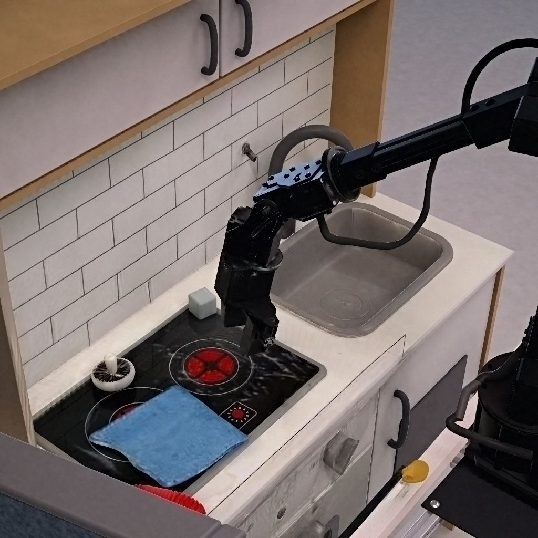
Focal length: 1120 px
Q1. the round brush at column 109, row 373 how wide
A. 7 cm B. 5 cm
A1. B

Q2. What is the distance between the camera and the cube at column 197, row 300?
A. 55 cm B. 194 cm C. 128 cm D. 84 cm
A2. C

Q3. Say which is nearer to the lens: the blue cloth at column 176, row 425 or the tap spout at column 338, row 140.
A. the tap spout B. the blue cloth
A3. B

